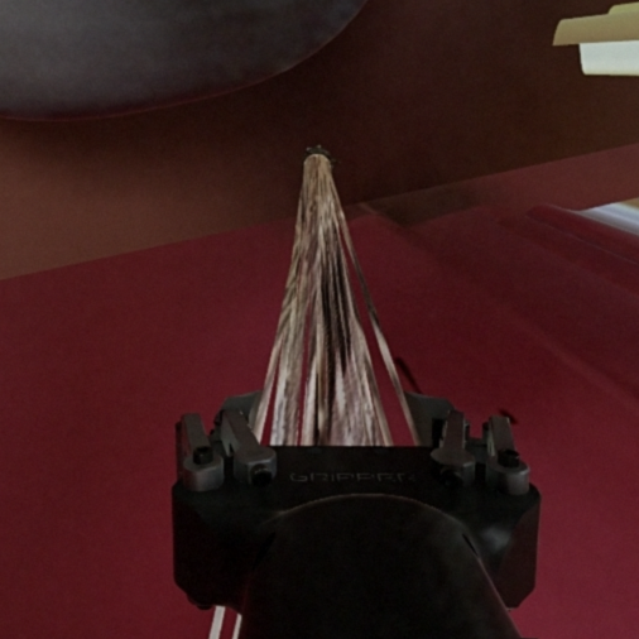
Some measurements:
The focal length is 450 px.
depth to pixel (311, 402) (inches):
7.6
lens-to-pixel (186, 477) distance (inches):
4.4
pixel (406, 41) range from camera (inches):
24.9
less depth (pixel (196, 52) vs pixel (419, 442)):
pixel (419, 442)
